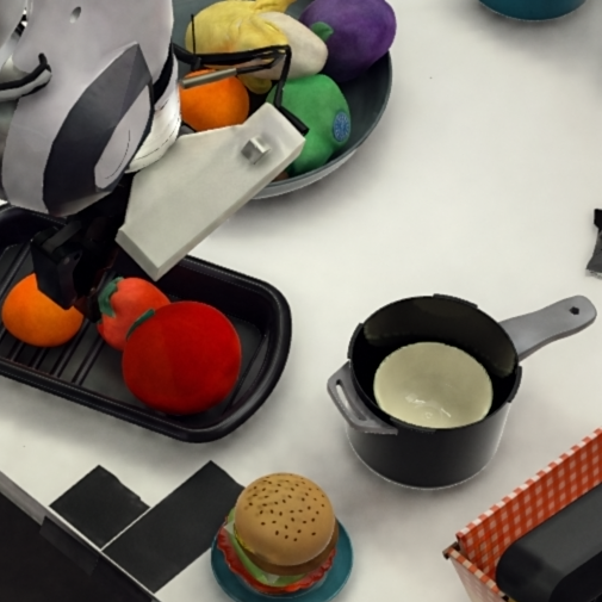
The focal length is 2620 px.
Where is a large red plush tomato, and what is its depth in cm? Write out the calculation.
Location: (185, 376)
Endpoints: (122, 358), (240, 358)
Apparent span = 240 - 122 = 118 px
True span ~ 8.1 cm
Distance = focal length * true span / apparent span = 2620 * 8.1 / 118 = 179.8 cm
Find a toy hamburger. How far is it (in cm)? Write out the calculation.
Location: (289, 550)
Endpoints: (244, 580), (320, 488)
Apparent span = sqrt((320 - 244)**2 + (580 - 488)**2) = 119 px
True span ~ 7.8 cm
Distance = focal length * true span / apparent span = 2620 * 7.8 / 119 = 171.7 cm
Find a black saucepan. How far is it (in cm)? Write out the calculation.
Location: (368, 427)
Endpoints: (378, 308), (509, 407)
Apparent span = sqrt((509 - 378)**2 + (407 - 308)**2) = 164 px
True span ~ 11.6 cm
Distance = focal length * true span / apparent span = 2620 * 11.6 / 164 = 185.3 cm
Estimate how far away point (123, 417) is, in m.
1.793
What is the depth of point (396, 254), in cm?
192.0
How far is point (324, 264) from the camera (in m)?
1.913
